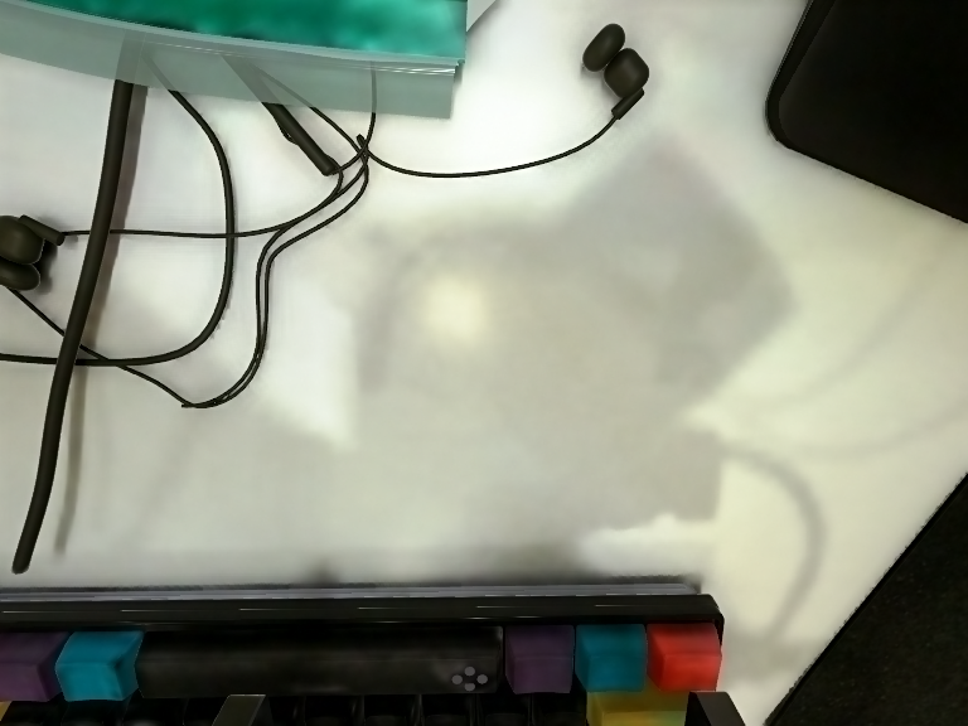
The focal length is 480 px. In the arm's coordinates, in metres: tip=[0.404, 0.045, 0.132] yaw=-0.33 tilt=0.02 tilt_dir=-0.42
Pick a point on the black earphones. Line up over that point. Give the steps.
Black earphones: pixel (618, 78)
Going straight down, the gripper lands at: (477, 526)
Offset right in the picture ≈ 0.038 m
Offset up in the picture ≈ 0.140 m
Picture right, in the arm's axes = (cos(yaw), sin(yaw)) = (cos(-0.33), sin(-0.33)) = (0.946, -0.324)
Picture up, in the arm's axes = (-sin(yaw), cos(yaw)) = (0.324, 0.946)
Move = offset right · picture right + offset up · picture up = 0.038 · (0.946, -0.324) + 0.140 · (0.324, 0.946) = (0.081, 0.120) m
Goal = tip + move = (0.404, 0.045) + (0.081, 0.120) = (0.485, 0.165) m
Length of the move = √(0.081² + 0.120²) = 0.145 m
Already lined up (within 0.02 m)? 0.145 ≥ 0.02, so no
